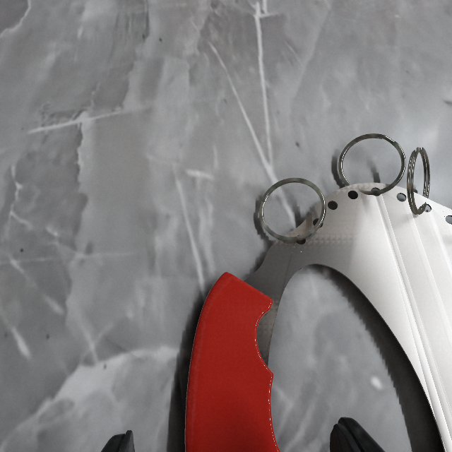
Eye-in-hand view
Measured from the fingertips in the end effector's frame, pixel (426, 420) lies 6 centimetres to the right, 3 centimetres down and 3 centimetres forward.
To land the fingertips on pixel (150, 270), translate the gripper 3 centimetres to the left, 1 centimetre up and 7 centimetres forward.
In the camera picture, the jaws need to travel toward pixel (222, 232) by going up.
